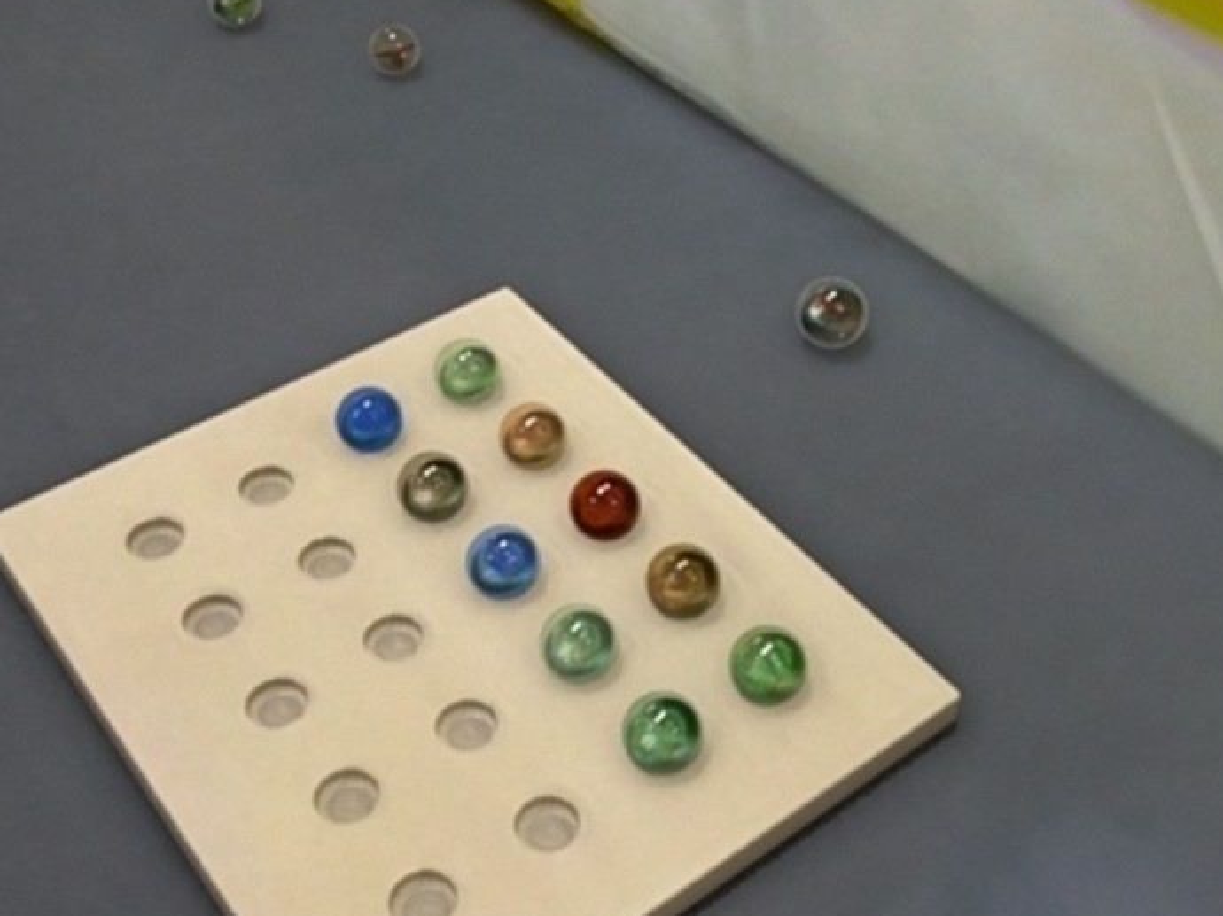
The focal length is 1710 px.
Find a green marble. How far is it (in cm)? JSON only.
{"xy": [663, 748], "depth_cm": 28.8}
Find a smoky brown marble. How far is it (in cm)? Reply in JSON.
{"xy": [447, 484], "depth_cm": 33.2}
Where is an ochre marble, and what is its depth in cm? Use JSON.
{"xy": [692, 585], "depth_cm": 31.5}
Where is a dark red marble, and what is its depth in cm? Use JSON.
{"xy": [615, 512], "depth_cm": 32.9}
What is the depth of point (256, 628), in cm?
31.6
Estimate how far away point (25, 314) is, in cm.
39.4
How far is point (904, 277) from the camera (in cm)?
41.4
